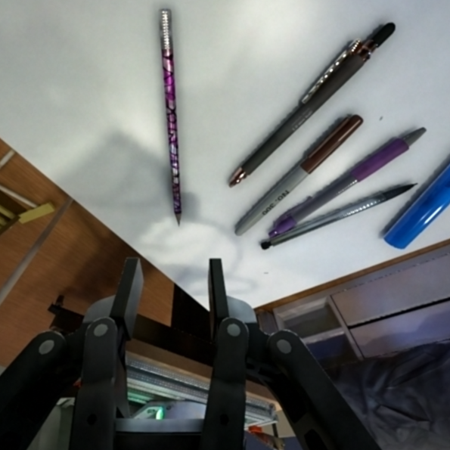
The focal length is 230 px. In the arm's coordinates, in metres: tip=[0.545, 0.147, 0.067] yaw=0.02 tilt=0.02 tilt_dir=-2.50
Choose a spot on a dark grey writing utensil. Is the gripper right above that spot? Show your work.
Dark grey writing utensil: at (329, 85)
Going straight down, the gripper lands at: (182, 186)
Error right in the picture ≈ 0.101 m
Error up in the picture ≈ 0.082 m
Picture right, in the arm's axes = (cos(yaw), sin(yaw)) = (cos(0.02), sin(0.02)) = (1.000, 0.020)
Picture up, in the arm's axes = (-sin(yaw), cos(yaw)) = (-0.020, 1.000)
Move = error right * picture right + error up * picture up = 0.101 * (1.000, 0.020) + 0.082 * (-0.020, 1.000) = (0.099, 0.084) m
Goal = tip + move = (0.545, 0.147) + (0.099, 0.084) = (0.644, 0.231) m
Length of the move = sqrt(0.099^2 + 0.084^2) = 0.130 m
Lined up (within 0.02 m)? 0.130 >= 0.02, so no
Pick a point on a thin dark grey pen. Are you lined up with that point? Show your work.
Thin dark grey pen: at (348, 212)
Going straight down, the gripper lands at: (182, 186)
Error right in the picture ≈ 0.158 m
Error up in the picture ≈ -0.023 m
Picture right, in the arm's axes = (cos(yaw), sin(yaw)) = (cos(0.02), sin(0.02)) = (1.000, 0.020)
Picture up, in the arm's axes = (-sin(yaw), cos(yaw)) = (-0.020, 1.000)
Move = error right * picture right + error up * picture up = 0.158 * (1.000, 0.020) + (-0.023) * (-0.020, 1.000) = (0.158, -0.020) m
Goal = tip + move = (0.545, 0.147) + (0.158, -0.020) = (0.703, 0.127) m
Length of the move = sqrt(0.158^2 + (-0.020)^2) = 0.159 m
Lined up (within 0.02 m)? 0.159 >= 0.02, so no
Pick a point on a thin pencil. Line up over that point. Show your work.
Thin pencil: at (166, 45)
Going straight down, the gripper lands at: (182, 186)
Error right in the picture ≈ -0.007 m
Error up in the picture ≈ 0.103 m
Picture right, in the arm's axes = (cos(yaw), sin(yaw)) = (cos(0.02), sin(0.02)) = (1.000, 0.020)
Picture up, in the arm's axes = (-sin(yaw), cos(yaw)) = (-0.020, 1.000)
Move = error right * picture right + error up * picture up = -0.007 * (1.000, 0.020) + 0.103 * (-0.020, 1.000) = (-0.009, 0.103) m
Goal = tip + move = (0.545, 0.147) + (-0.009, 0.103) = (0.536, 0.250) m
Length of the move = sqrt((-0.009)^2 + 0.103^2) = 0.103 m
Already lined up (within 0.02 m)? 0.103 >= 0.02, so no
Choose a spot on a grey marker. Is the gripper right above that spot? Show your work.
Grey marker: at (278, 195)
Going straight down, the gripper lands at: (182, 186)
Error right in the picture ≈ 0.086 m
Error up in the picture ≈ -0.003 m
Picture right, in the arm's axes = (cos(yaw), sin(yaw)) = (cos(0.02), sin(0.02)) = (1.000, 0.020)
Picture up, in the arm's axes = (-sin(yaw), cos(yaw)) = (-0.020, 1.000)
Move = error right * picture right + error up * picture up = 0.086 * (1.000, 0.020) + (-0.003) * (-0.020, 1.000) = (0.086, -0.001) m
Goal = tip + move = (0.545, 0.147) + (0.086, -0.001) = (0.631, 0.146) m
Length of the move = sqrt(0.086^2 + (-0.001)^2) = 0.086 m
Lined up (within 0.02 m)? 0.086 >= 0.02, so no
